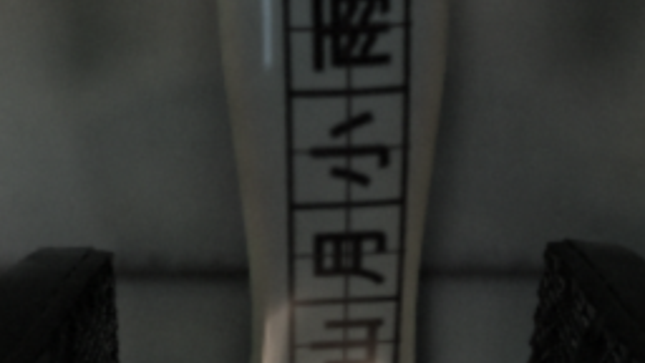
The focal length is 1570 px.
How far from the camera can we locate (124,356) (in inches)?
5.75

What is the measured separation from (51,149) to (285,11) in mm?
28

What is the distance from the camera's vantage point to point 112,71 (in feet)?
0.42

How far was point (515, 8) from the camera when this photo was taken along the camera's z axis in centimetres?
12.4

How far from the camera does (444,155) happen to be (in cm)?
13.3

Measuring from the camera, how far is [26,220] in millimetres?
137

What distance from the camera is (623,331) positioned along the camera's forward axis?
96mm

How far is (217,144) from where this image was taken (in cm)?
13.2

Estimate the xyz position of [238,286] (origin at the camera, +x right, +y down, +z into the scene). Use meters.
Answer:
(-0.008, 0.009, 0.141)

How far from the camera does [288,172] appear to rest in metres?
0.12

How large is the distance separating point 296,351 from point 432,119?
25 mm

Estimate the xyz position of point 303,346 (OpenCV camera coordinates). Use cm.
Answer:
(-0.2, 1.4, 13.3)
